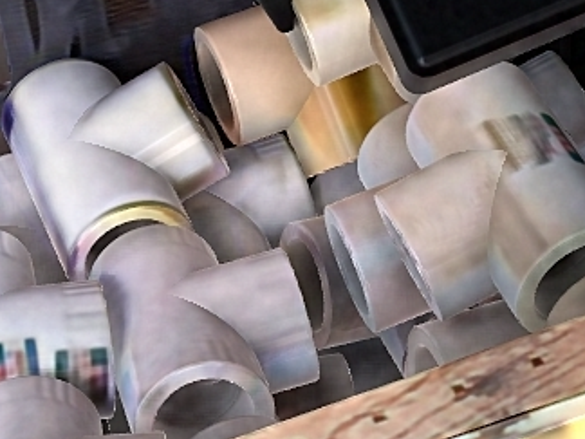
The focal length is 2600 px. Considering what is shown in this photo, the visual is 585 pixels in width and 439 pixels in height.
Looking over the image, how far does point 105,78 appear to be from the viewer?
0.68 metres

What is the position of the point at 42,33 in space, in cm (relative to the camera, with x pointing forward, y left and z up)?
(66.8, 6.4, 4.8)

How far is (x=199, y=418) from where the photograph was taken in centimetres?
62.3

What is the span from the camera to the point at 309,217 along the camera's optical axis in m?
0.68

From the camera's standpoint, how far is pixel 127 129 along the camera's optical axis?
25.69 inches

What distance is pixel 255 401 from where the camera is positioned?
23.79 inches

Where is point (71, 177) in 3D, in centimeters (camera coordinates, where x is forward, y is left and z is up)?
(64.9, 5.5, 1.0)

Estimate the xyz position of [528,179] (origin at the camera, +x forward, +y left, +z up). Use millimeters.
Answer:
(583, -53, 9)

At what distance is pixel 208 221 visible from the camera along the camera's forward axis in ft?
2.20

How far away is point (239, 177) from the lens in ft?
2.23

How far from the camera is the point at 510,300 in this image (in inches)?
22.86

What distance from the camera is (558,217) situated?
57.4 cm
